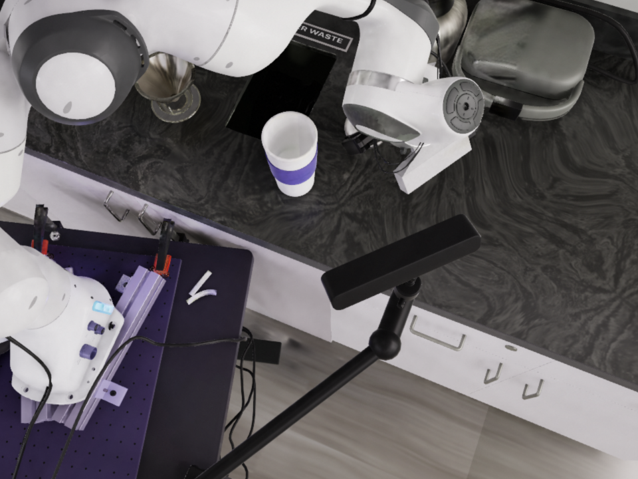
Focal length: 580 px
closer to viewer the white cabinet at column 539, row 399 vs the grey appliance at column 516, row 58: grey appliance
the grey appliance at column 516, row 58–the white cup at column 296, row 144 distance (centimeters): 41.3
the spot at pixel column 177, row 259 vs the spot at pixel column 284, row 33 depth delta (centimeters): 50.0
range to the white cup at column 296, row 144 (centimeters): 100.2
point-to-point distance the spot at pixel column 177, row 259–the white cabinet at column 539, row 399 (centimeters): 87.6
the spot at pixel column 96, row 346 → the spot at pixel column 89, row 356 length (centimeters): 5.3
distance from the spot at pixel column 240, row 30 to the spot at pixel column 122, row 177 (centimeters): 55.6
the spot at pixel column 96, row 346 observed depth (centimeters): 100.6
